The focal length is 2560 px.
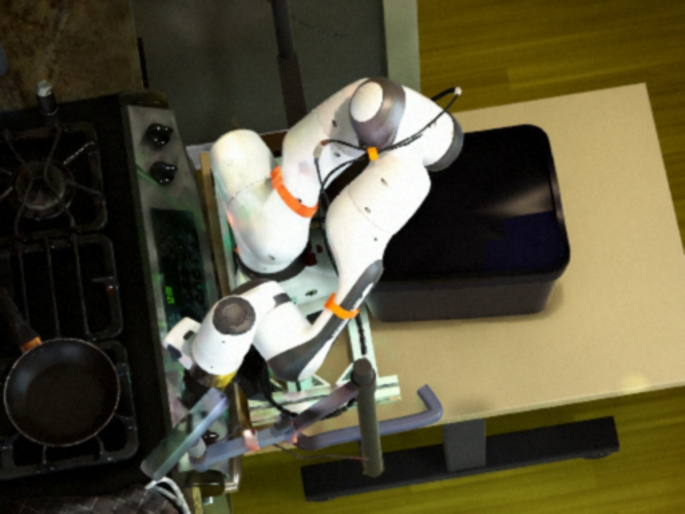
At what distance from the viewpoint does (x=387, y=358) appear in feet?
15.259

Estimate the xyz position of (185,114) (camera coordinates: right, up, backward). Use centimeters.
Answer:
(-34.1, 30.9, -555.5)

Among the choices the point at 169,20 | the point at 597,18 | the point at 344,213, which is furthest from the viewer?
the point at 597,18

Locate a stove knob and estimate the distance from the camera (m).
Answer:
(165, 173), 4.732 m

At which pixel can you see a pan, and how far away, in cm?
(50, 379), 449.2 cm

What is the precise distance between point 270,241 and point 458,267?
0.376 metres

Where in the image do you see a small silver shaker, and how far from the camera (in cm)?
(48, 107), 475.5 cm

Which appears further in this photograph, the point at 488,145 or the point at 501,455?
the point at 501,455

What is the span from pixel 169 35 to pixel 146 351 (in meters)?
0.917

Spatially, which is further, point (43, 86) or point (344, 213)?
point (43, 86)

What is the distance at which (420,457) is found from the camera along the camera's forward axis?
5.310 meters

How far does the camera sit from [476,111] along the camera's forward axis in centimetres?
485.0

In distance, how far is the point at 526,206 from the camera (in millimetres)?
4514

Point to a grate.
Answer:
(80, 241)

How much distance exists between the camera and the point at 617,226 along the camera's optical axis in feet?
15.531

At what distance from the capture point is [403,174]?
4104mm

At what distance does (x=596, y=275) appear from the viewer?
4.696 metres

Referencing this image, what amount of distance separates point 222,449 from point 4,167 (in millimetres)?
885

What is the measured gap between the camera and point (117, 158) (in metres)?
4.736

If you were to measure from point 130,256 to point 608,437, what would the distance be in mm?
1201

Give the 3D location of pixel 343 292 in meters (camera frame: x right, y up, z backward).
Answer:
(0.001, -0.058, -4.164)
